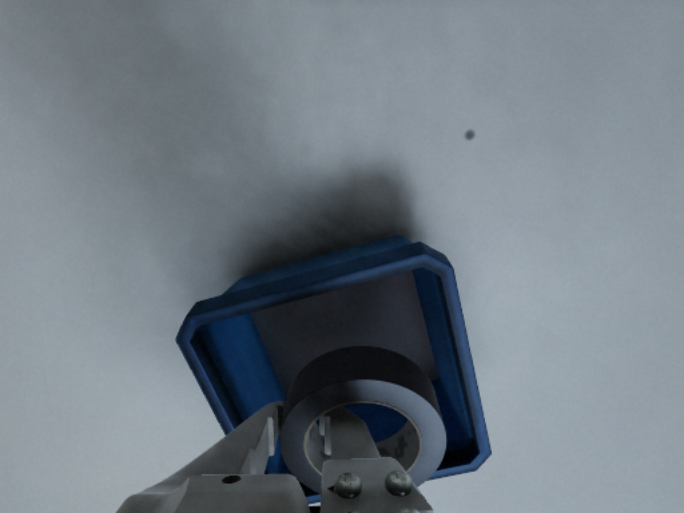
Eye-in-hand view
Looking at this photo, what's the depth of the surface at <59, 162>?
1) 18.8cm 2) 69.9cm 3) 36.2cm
1
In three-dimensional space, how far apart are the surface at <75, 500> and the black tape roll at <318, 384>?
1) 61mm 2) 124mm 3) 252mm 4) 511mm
3
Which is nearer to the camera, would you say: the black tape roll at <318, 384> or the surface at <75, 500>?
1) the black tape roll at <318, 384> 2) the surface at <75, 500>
1
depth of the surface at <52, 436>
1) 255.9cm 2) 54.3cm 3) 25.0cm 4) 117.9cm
3
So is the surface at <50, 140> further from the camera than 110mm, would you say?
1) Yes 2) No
1
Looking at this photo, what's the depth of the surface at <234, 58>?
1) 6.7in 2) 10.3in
1
